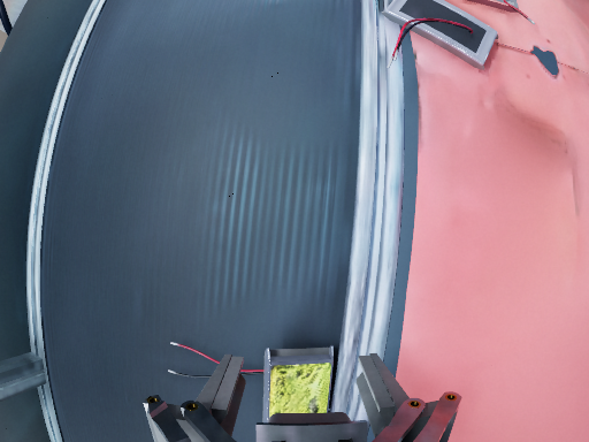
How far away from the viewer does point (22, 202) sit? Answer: 32.3 cm
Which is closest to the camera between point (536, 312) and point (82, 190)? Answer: Point (536, 312)
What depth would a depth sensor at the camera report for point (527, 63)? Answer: 22.6 cm
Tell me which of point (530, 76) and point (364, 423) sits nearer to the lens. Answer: Point (364, 423)
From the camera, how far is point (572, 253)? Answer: 20.9 cm
